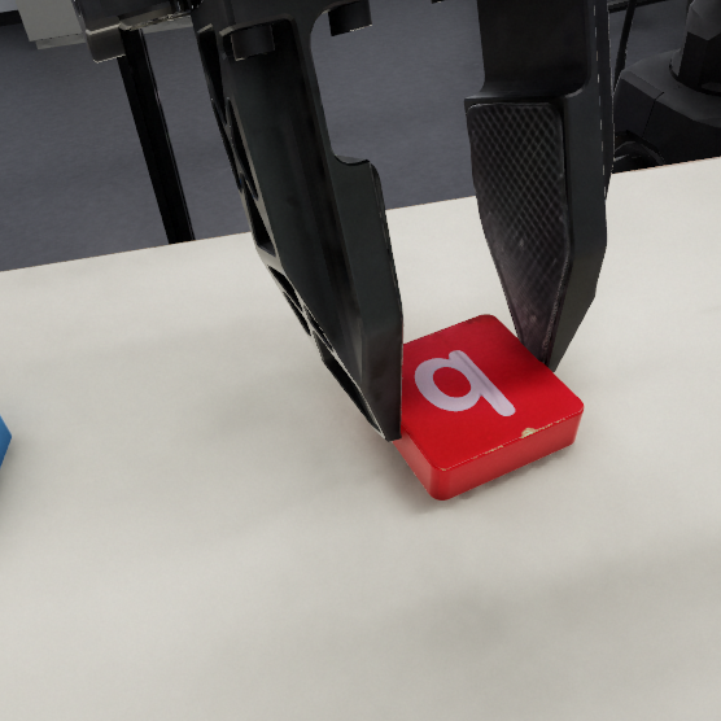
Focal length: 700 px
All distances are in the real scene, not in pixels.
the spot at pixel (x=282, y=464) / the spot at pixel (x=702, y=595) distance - 7.5 centimetres
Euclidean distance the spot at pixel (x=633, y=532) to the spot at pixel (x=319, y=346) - 6.2 centimetres
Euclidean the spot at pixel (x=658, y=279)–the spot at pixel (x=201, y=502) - 12.0 centimetres
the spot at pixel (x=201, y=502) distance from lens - 13.1 centimetres
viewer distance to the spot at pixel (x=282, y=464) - 13.7 centimetres
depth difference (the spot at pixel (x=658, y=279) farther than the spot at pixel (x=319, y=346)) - 4.8 centimetres
